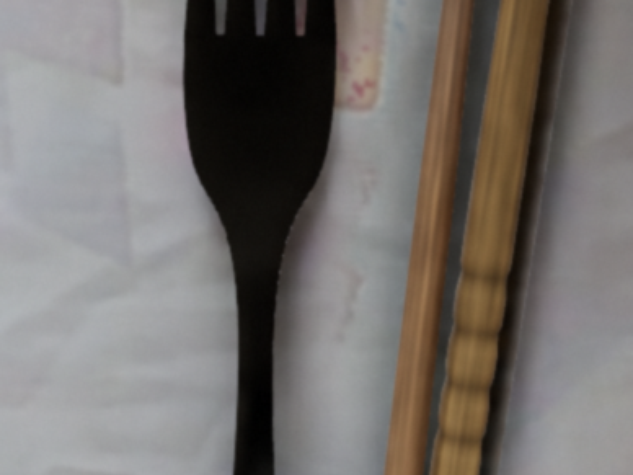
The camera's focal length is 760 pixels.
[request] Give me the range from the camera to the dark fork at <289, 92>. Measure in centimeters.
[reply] about 12.0 cm
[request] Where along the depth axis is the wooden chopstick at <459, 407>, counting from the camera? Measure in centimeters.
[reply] about 12.4 cm
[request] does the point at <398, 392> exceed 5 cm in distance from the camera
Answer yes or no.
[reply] yes
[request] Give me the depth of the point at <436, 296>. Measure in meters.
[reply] about 0.123 m
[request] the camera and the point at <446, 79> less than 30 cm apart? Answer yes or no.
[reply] yes
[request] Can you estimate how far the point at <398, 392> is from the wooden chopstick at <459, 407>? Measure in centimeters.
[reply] about 1.0 cm
